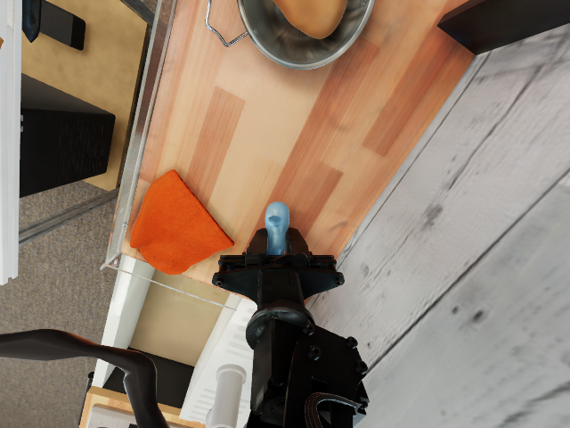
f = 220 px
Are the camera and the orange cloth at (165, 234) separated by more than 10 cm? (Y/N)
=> Y
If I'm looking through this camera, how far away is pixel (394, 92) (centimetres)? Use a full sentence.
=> Pixel (394, 92) lies at roughly 20.8 cm from the camera.
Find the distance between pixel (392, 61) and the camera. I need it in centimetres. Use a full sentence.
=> The range from the camera to pixel (392, 61) is 19.8 cm.
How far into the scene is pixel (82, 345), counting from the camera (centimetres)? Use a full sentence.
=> The distance between the lens and pixel (82, 345) is 5.5 cm.
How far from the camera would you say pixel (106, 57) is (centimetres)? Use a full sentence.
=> The depth of pixel (106, 57) is 45.7 cm.
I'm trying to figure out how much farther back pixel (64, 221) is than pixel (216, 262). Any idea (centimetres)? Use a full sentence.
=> Measured from the camera, pixel (64, 221) sits behind pixel (216, 262) by 14.2 cm.
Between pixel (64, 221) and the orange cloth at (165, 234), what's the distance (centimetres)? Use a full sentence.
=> Between pixel (64, 221) and the orange cloth at (165, 234), the distance is 36.0 cm.
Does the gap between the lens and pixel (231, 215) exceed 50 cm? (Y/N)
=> N
